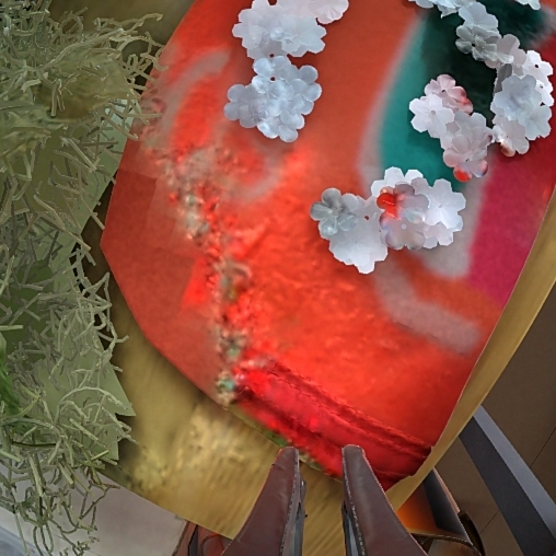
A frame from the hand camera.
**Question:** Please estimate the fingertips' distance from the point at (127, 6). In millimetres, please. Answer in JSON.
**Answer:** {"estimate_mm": 257}

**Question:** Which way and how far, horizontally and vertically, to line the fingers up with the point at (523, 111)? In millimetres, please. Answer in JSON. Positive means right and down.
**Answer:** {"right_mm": 100, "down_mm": -94}

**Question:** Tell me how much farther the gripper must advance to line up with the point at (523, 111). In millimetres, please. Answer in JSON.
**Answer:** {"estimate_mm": 108}

